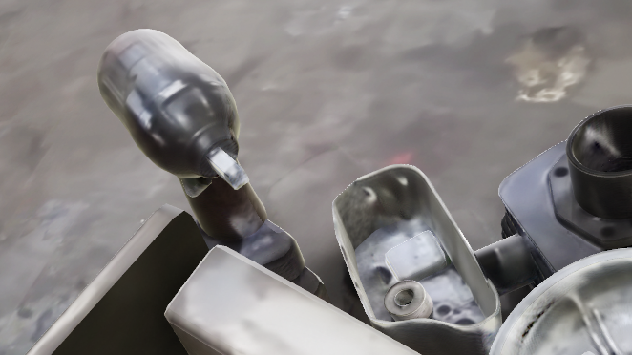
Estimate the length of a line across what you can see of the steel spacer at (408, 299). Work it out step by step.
Physical span: about 3.6 cm
Opposite edges: (384, 302), (430, 297)
Span in pixels = sqrt((430 - 384)^2 + (302 - 297)^2) = 46 px
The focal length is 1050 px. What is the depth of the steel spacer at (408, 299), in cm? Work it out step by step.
Distance = focal length * physical span / span in pixels = 1050 * 3.6 / 46 = 82.2 cm
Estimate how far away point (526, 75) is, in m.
0.962
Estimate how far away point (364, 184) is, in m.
0.854
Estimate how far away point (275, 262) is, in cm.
79.1
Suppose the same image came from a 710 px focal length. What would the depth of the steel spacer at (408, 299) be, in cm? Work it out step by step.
Distance = focal length * physical span / span in pixels = 710 * 3.6 / 46 = 55.6 cm
